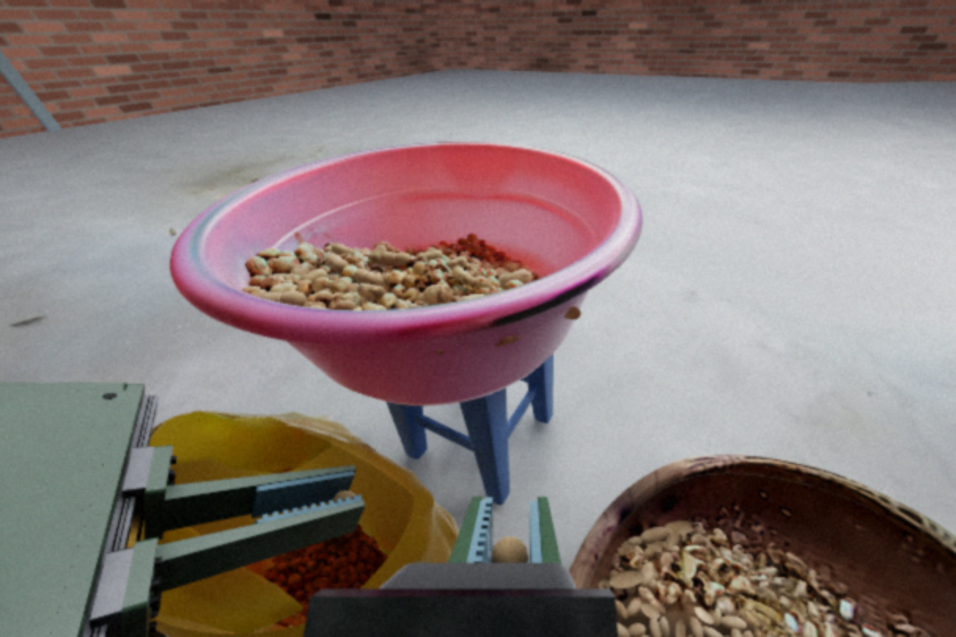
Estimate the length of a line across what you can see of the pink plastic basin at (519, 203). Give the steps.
Real size ≈ 29.4 cm
Edge pixels: (171, 273), (611, 273)
Size in the image = 611 - 171 = 440 px
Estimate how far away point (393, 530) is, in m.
0.431
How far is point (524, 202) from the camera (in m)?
0.483
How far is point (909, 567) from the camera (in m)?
0.418
